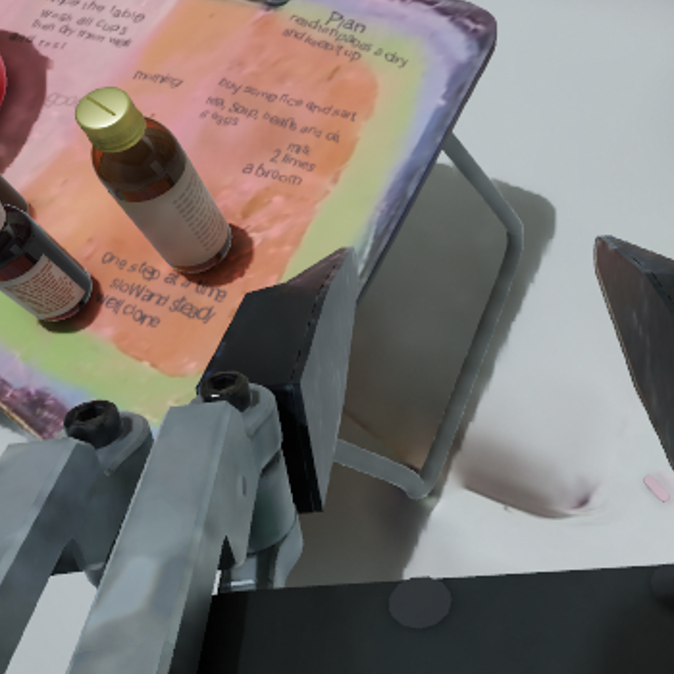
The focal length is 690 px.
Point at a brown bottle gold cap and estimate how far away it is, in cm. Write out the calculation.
Position in the image: (155, 207)
Edges: (131, 221), (200, 175)
Apparent span = √((200 − 131)² + (221 − 175)²) = 83 px
True span ≈ 4.8 cm
Distance = focal length × true span ÷ apparent span = 690 × 4.8 ÷ 83 = 39.9 cm
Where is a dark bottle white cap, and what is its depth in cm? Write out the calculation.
Position in the image: (31, 249)
Edges: (2, 292), (52, 238)
Apparent span = √((52 − 2)² + (292 − 238)²) = 74 px
True span ≈ 4.3 cm
Distance = focal length × true span ÷ apparent span = 690 × 4.3 ÷ 74 = 40.1 cm
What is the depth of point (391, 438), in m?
0.686
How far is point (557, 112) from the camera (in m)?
0.863
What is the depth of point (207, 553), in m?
0.051
